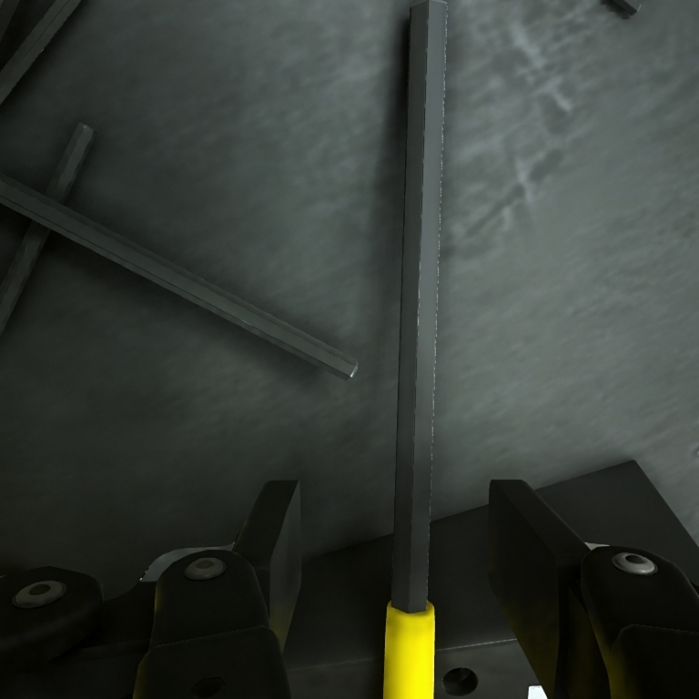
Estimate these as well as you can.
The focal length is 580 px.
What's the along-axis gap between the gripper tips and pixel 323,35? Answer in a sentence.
The fingertips would draw level with pixel 323,35 after a forward move of 1.9 cm.
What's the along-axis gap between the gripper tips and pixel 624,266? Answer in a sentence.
The fingertips would draw level with pixel 624,266 after a forward move of 4.5 cm.
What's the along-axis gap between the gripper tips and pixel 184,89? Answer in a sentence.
The fingertips would draw level with pixel 184,89 after a forward move of 1.5 cm.
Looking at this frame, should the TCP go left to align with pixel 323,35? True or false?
true
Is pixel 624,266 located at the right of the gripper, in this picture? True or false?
true
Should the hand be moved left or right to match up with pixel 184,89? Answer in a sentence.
In the photo, pixel 184,89 is found to the left of the gripper.
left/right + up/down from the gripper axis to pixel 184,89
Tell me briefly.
Shift 4.5 cm to the left and 9.2 cm up.
